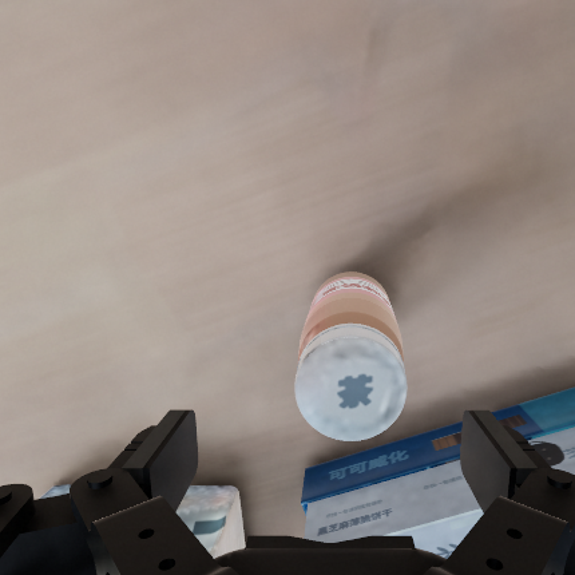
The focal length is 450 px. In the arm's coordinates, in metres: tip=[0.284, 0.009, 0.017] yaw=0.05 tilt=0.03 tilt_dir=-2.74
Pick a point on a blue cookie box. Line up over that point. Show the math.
Blue cookie box: at (328, 479)
Where the gripper would land: (329, 418)
Offset right in the picture ≈ -0.004 m
Offset up in the picture ≈ -0.109 m
Picture right, in the arm's axes = (cos(yaw), sin(yaw)) = (cos(0.05), sin(0.05)) = (0.999, 0.050)
Picture up, in the arm's axes = (-sin(yaw), cos(yaw)) = (-0.050, 0.999)
Move = offset right × picture right + offset up × picture up = -0.004 × (0.999, 0.050) + (-0.109) × (-0.050, 0.999) = (0.001, -0.109) m
Goal = tip + move = (0.284, 0.009) + (0.001, -0.109) = (0.285, -0.100) m
Length of the move = √(0.001² + (-0.109)²) = 0.109 m
Lined up before moving (within 0.02 m)? 0.109 ≥ 0.02, so no
